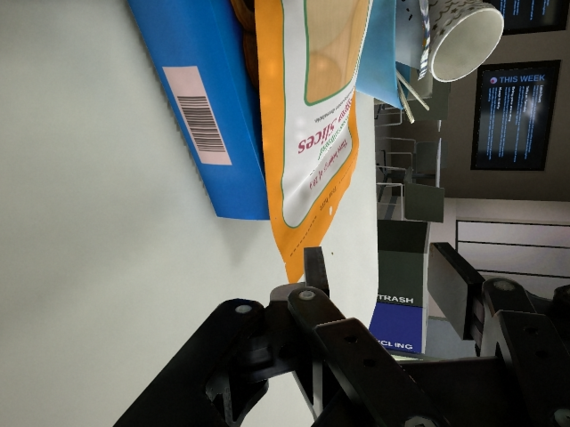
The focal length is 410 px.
The camera is separated from the orange packet at pixel (289, 47) by 19 cm.
Along the camera's viewing axis, the white paper cup at pixel (464, 34) is 49 cm out.
The range offset of the spot at pixel (198, 275) beyond the spot at pixel (225, 34) is 6 cm.
